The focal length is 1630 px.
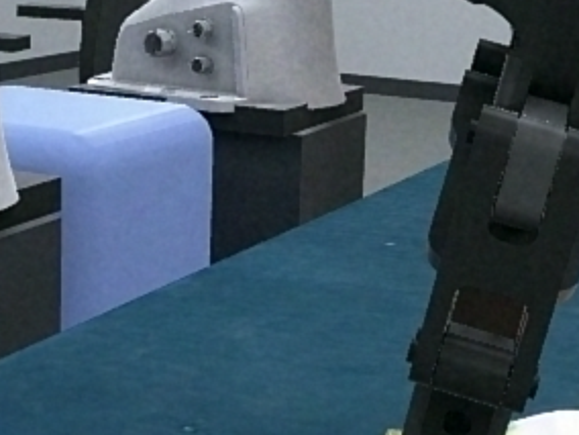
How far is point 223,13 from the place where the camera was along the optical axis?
132.9 cm

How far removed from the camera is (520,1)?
335 millimetres

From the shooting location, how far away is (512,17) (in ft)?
1.107

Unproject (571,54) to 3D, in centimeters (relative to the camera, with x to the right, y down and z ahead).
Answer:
(5.8, -3.4, 33.5)

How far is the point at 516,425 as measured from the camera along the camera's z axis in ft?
1.817

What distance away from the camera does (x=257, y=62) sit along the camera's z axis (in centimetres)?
132.7

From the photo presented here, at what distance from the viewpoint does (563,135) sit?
1.030 ft

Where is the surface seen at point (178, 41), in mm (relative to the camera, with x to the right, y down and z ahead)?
(-93, -147, 1359)

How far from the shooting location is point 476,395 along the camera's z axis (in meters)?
0.329

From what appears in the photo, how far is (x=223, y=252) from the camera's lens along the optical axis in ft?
4.485

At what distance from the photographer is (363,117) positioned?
1436mm

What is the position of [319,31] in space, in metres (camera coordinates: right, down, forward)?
(0.025, -0.155, 1.353)

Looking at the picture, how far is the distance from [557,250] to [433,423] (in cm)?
5.7
